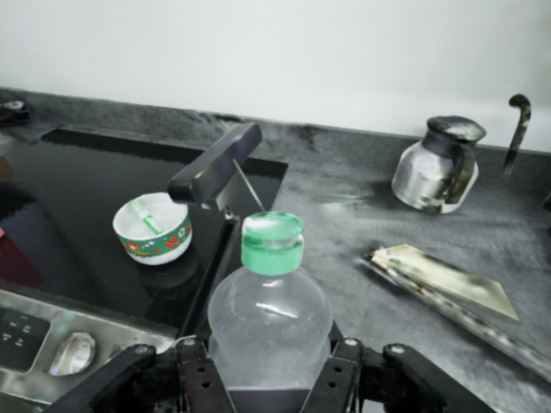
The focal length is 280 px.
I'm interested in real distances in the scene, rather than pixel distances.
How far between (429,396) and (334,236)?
19.28 inches

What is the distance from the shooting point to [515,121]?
0.653m

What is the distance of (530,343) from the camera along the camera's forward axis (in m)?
0.421

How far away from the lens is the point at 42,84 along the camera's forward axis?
2.976ft

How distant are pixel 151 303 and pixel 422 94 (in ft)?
2.388

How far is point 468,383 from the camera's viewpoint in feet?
1.238

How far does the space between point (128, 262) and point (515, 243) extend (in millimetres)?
770

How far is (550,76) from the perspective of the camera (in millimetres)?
586

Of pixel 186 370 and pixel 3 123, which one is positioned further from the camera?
pixel 3 123

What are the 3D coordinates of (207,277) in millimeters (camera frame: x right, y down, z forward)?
(-81, 85, 330)

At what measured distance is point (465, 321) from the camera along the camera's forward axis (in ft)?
1.392

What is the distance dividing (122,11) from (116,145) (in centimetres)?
35.4

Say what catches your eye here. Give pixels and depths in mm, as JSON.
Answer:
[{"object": "green marker", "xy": [152, 224], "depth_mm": 490}, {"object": "long thin rod", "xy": [547, 367], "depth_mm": 374}, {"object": "stove knob", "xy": [75, 351], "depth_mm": 387}, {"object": "steel coffee carafe", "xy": [442, 156], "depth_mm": 588}, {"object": "dark lumpy package", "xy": [15, 108], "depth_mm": 899}, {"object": "pale yellow-green slab", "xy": [431, 270], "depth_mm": 496}]

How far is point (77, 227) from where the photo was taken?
0.573m

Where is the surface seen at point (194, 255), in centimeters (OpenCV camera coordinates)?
(-15.5, 9.3, 52.4)

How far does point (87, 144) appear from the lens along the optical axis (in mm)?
840

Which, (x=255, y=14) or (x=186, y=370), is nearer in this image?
(x=186, y=370)

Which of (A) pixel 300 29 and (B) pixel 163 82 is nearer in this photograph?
(A) pixel 300 29
